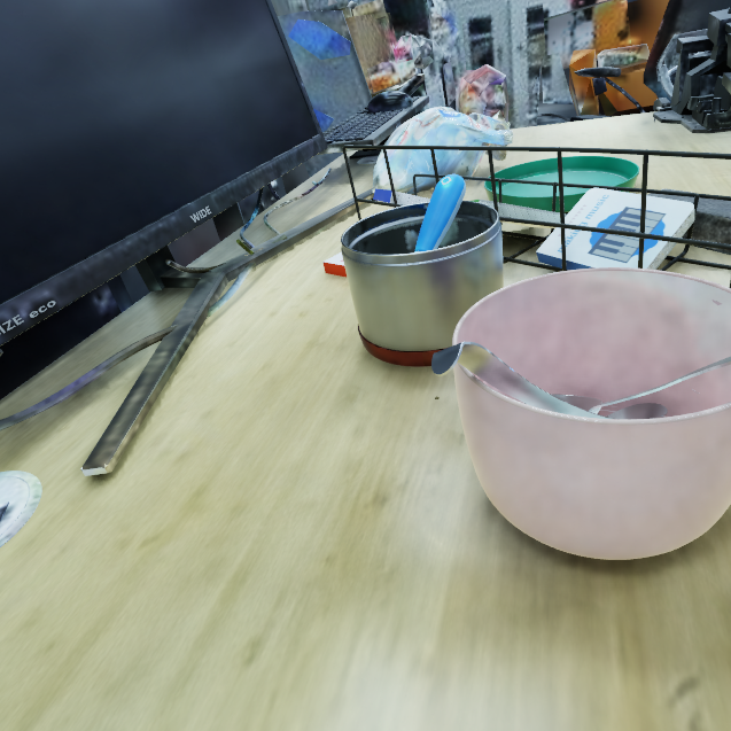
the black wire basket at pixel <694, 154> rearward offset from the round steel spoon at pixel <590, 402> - 6 cm
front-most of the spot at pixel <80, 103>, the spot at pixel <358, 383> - the spot at pixel <358, 383>
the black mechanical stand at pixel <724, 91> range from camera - 79 cm
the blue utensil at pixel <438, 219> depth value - 40 cm
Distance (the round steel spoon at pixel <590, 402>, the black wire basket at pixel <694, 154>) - 19 cm
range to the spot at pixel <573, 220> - 48 cm
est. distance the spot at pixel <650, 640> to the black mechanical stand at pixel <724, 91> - 90 cm
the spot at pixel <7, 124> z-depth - 41 cm
